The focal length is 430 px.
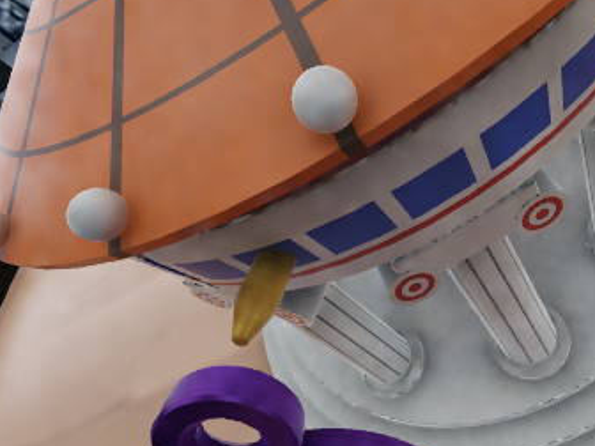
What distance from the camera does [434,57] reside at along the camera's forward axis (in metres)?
0.044

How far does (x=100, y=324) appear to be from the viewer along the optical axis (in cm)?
35.8

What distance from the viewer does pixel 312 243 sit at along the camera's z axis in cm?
7.6

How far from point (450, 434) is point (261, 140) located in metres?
0.141

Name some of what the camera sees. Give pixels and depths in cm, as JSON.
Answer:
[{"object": "column", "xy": [486, 276], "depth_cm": 9.5}, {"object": "capital", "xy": [402, 284], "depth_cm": 8.7}]

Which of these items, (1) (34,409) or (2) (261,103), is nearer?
(2) (261,103)

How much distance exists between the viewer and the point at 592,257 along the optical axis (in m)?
0.142

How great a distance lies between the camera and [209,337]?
27.7 cm

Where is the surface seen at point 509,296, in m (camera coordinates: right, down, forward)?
(0.054, 0.019, 0.102)

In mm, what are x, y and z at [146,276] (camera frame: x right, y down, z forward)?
(-109, 41, 359)

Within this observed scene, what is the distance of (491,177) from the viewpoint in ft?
0.228

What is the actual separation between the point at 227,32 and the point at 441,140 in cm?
3.2

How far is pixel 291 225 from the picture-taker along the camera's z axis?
7.1 cm

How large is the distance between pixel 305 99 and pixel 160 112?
2.7 centimetres

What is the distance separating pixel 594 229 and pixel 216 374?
147 mm

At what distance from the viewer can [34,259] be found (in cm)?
7.6
